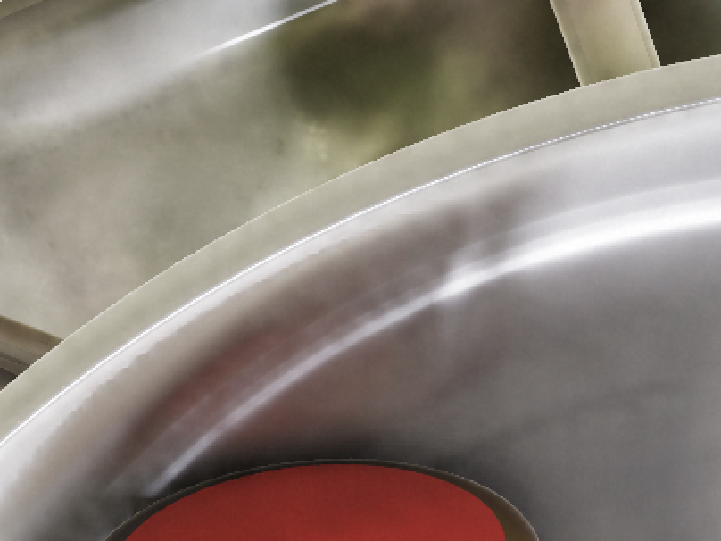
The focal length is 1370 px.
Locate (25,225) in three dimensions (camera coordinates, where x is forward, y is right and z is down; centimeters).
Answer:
(19.1, -4.6, -0.6)

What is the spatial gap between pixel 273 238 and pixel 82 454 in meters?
0.044

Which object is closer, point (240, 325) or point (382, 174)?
point (382, 174)

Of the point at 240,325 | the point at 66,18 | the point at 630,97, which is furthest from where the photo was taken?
the point at 66,18

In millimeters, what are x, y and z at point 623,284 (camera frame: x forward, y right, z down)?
(131, 25, 1)

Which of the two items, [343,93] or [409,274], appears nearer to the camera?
[409,274]

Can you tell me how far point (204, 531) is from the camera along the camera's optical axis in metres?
0.123

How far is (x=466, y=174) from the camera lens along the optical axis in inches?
3.43

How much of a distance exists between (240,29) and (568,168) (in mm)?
74

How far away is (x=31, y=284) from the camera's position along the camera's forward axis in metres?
0.194

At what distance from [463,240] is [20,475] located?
0.043m

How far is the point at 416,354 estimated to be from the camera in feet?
0.438

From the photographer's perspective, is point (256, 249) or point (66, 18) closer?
point (256, 249)

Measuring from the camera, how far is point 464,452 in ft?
0.460

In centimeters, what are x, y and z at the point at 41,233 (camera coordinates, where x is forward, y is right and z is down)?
(19.1, -4.4, -0.5)

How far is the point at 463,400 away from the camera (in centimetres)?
13.7

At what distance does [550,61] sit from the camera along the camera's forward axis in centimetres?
18.1

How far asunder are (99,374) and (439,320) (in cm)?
4.6

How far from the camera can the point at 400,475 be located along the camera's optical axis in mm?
131

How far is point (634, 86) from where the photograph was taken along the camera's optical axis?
0.280 feet

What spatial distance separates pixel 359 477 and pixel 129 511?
2.3cm

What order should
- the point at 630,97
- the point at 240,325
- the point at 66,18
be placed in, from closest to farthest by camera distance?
the point at 630,97, the point at 240,325, the point at 66,18
